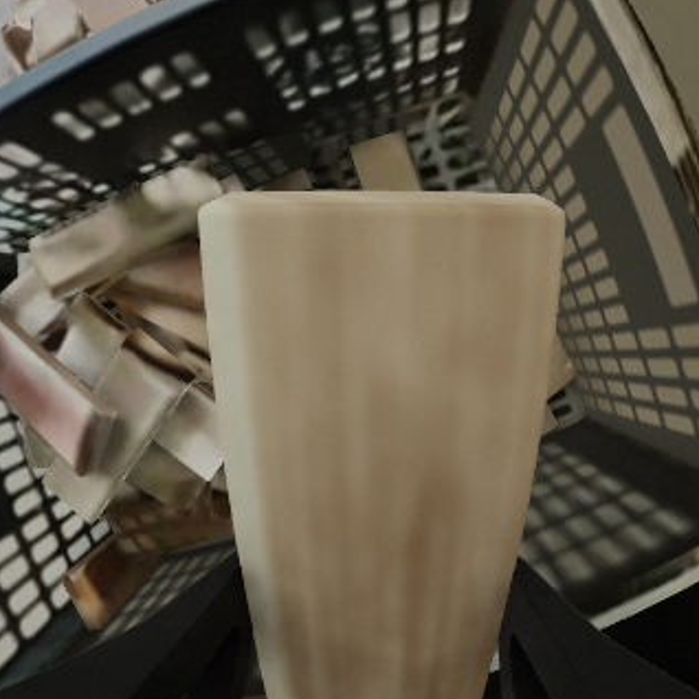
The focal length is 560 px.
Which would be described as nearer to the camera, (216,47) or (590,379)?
(216,47)

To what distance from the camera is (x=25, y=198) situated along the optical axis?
12.68 inches

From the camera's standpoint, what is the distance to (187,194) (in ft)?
1.143

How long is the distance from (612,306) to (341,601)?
0.309 m

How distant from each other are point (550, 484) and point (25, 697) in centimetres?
38.0

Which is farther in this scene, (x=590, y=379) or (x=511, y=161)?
(x=590, y=379)

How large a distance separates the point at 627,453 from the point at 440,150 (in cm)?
29.6

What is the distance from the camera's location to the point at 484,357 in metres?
0.074

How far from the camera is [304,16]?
0.810 feet

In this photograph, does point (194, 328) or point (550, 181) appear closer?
point (550, 181)

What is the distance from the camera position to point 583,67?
0.243m

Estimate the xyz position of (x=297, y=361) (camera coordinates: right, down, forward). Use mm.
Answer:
(-7, 2, 77)

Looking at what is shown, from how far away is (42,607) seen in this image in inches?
13.70

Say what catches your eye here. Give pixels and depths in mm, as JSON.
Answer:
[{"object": "light wooden plank", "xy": [407, 361], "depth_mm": 76}]

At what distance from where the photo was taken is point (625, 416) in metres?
0.389

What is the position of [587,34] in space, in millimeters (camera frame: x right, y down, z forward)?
(115, -148, 223)

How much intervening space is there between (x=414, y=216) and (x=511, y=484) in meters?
0.043

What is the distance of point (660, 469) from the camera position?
0.321 metres
